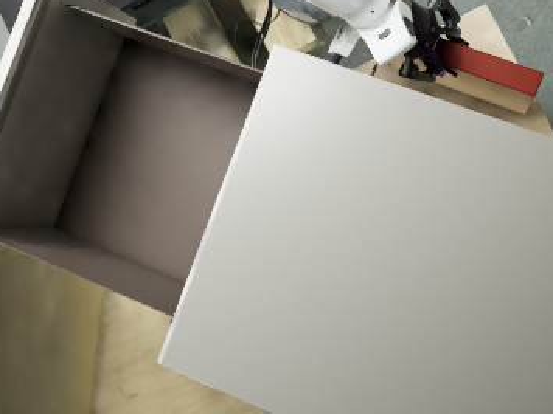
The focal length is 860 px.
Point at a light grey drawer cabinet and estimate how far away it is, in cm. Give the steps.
Position in the image: (326, 183)
Edges: (255, 406), (368, 75)
Span in the image = √((368 - 255)² + (406 - 75)²) = 350 px
Real span ≈ 37.7 cm
Distance from the camera = focal length · real span / span in the image = 860 · 37.7 / 350 = 92.6 cm
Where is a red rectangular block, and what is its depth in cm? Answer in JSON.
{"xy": [496, 82], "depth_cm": 133.7}
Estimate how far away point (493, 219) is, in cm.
89.4
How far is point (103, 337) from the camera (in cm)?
167.3
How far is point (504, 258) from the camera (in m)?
0.89
